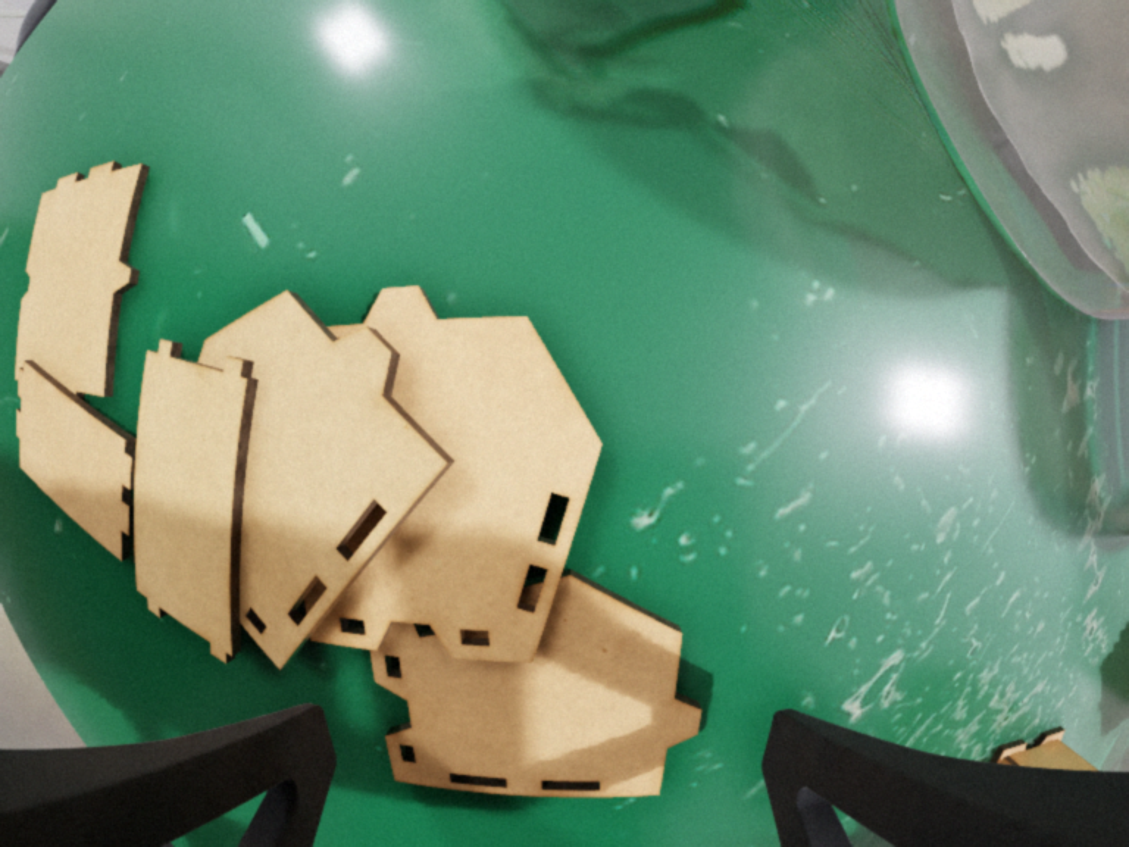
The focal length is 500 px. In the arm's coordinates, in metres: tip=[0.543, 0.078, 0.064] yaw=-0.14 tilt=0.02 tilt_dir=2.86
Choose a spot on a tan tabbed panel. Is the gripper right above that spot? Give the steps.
Tan tabbed panel: at (61, 253)
Where the gripper would land: (548, 720)
Offset right in the image: about -0.125 m
Offset up in the image: about 0.098 m
Image right, in the arm's axes = (cos(yaw), sin(yaw)) = (cos(-0.14), sin(-0.14)) = (0.990, -0.140)
Image up, in the arm's axes = (-sin(yaw), cos(yaw)) = (0.140, 0.990)
Move = offset right * image right + offset up * image up = -0.125 * (0.990, -0.140) + 0.098 * (0.140, 0.990) = (-0.110, 0.115) m
Goal = tip + move = (0.543, 0.078) + (-0.110, 0.115) = (0.433, 0.193) m
Length of the move = sqrt((-0.110)^2 + 0.115^2) = 0.159 m
Lined up (within 0.02 m)? 0.159 >= 0.02, so no
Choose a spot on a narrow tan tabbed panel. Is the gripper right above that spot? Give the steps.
Narrow tan tabbed panel: at (181, 558)
Where the gripper would land: (548, 720)
Offset right in the image: about -0.072 m
Offset up in the image: about 0.028 m
Image right, in the arm's axes = (cos(yaw), sin(yaw)) = (cos(-0.14), sin(-0.14)) = (0.990, -0.140)
Image up, in the arm's axes = (-sin(yaw), cos(yaw)) = (0.140, 0.990)
Move = offset right * image right + offset up * image up = -0.072 * (0.990, -0.140) + 0.028 * (0.140, 0.990) = (-0.067, 0.038) m
Goal = tip + move = (0.543, 0.078) + (-0.067, 0.038) = (0.476, 0.116) m
Length of the move = sqrt((-0.067)^2 + 0.038^2) = 0.077 m
Lined up (within 0.02 m)? 0.077 >= 0.02, so no
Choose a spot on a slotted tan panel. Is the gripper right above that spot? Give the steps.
Slotted tan panel: at (319, 418)
Where the gripper would land: (548, 720)
Offset right in the image: about -0.035 m
Offset up in the image: about 0.056 m
Image right, in the arm's axes = (cos(yaw), sin(yaw)) = (cos(-0.14), sin(-0.14)) = (0.990, -0.140)
Image up, in the arm's axes = (-sin(yaw), cos(yaw)) = (0.140, 0.990)
Move = offset right * image right + offset up * image up = -0.035 * (0.990, -0.140) + 0.056 * (0.140, 0.990) = (-0.027, 0.060) m
Goal = tip + move = (0.543, 0.078) + (-0.027, 0.060) = (0.516, 0.138) m
Length of the move = sqrt((-0.027)^2 + 0.060^2) = 0.066 m
Lined up (within 0.02 m)? 0.066 >= 0.02, so no
